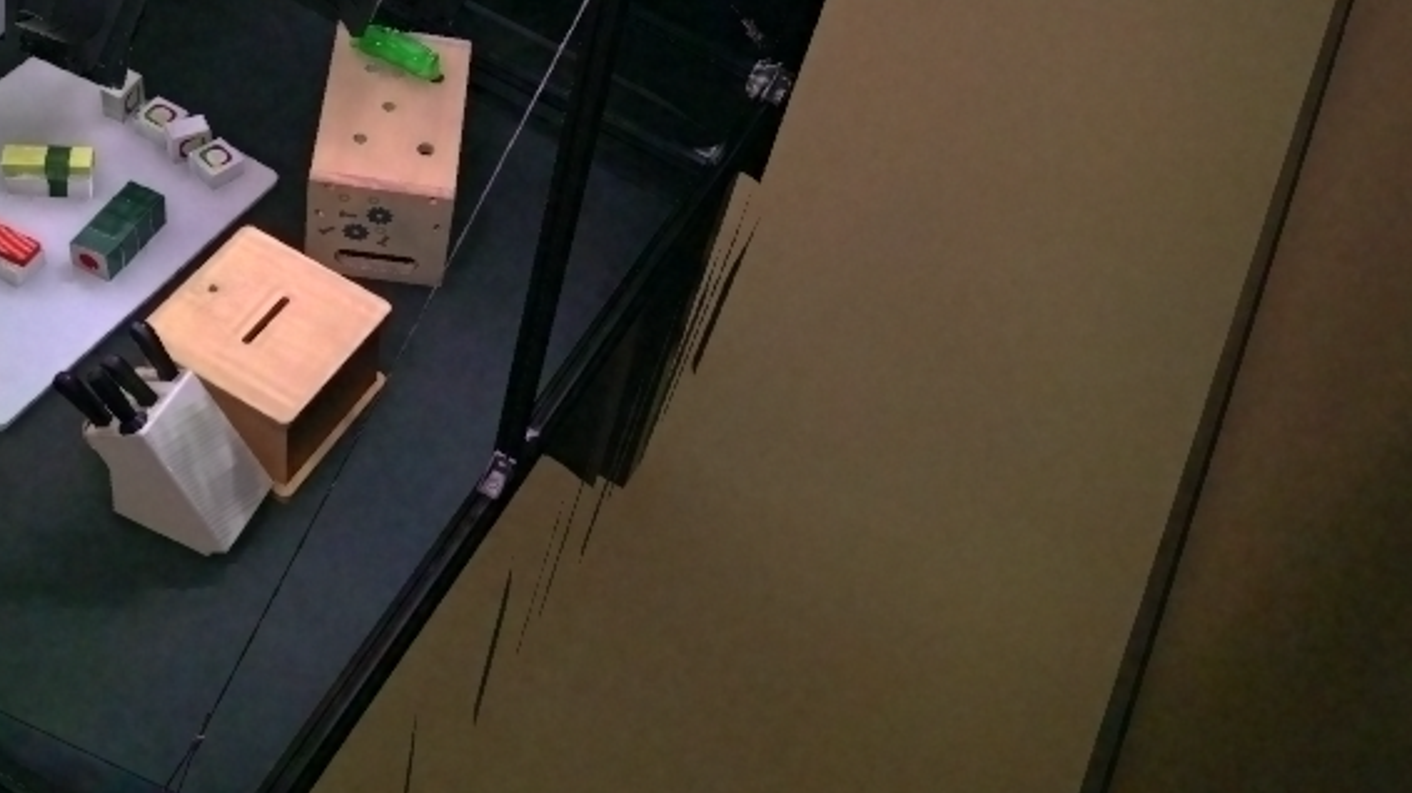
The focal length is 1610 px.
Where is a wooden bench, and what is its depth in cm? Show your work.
Position in the image: (367, 105)
Edge pixels: (316, 144), (458, 164)
Size in the image = sqrt((458 - 316)**2 + (164 - 144)**2) = 143 px
Physical size ~ 12.6 cm
Depth = focal length * physical size / size in the image = 1610 * 12.6 / 143 = 141.9 cm
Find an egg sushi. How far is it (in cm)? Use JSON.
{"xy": [36, 175], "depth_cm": 145.8}
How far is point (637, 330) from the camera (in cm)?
202.0
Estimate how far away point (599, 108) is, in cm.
106.7
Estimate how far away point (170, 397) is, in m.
1.232
